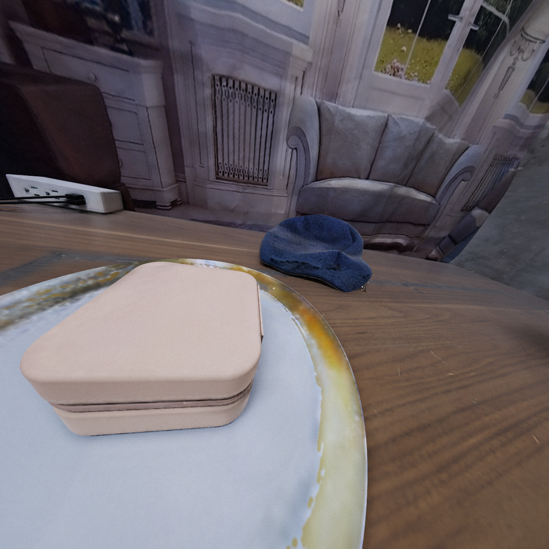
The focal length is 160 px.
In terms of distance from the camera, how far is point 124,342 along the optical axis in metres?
0.072

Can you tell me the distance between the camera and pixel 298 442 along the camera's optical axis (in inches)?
3.63

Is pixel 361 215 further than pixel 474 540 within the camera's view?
Yes

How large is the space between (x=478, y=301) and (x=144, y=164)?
0.862m

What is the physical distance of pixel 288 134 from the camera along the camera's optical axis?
1.354 feet

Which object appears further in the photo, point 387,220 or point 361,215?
point 387,220

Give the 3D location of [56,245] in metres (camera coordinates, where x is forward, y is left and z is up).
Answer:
(0.215, 0.290, 0.038)

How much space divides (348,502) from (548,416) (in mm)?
236

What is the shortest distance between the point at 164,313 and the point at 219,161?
447 mm

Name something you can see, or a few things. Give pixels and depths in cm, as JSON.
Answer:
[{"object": "blue cloth", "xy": [338, 262], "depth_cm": 28.9}, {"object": "pink box", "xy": [137, 330], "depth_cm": 7.8}]

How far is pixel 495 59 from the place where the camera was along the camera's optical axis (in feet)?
1.445

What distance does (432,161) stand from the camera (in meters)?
0.558

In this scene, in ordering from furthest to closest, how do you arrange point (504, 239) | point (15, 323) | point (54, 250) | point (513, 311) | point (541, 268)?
point (504, 239) > point (541, 268) > point (513, 311) > point (54, 250) > point (15, 323)

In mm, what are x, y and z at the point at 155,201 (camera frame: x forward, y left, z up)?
(420, 308, 190)

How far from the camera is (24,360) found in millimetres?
59

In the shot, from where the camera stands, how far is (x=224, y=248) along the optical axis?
1.089ft

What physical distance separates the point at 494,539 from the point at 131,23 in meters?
0.702

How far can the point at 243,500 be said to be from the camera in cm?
7.2
